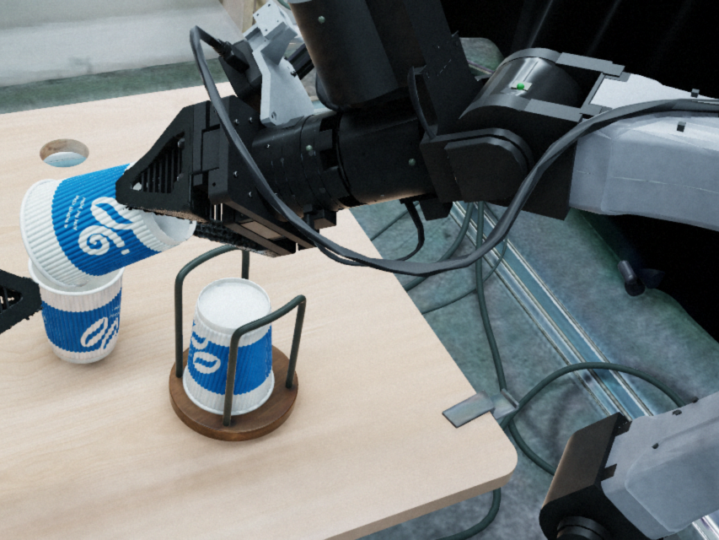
[request] If I drew a straight line from the brown round cup holder @ [220, 426] to the paper cup @ [56, 214], how long would it be? (Unit: mm)
[reply] 242
[request] Quick one: how much further out is the surface at [425, 311] than the surface at [669, 213]? (Unit: mm)
[reply] 1288
[request] If I'm looking through this camera, how far away is the paper cup @ [56, 214]? (Unit: mm)
[reply] 620
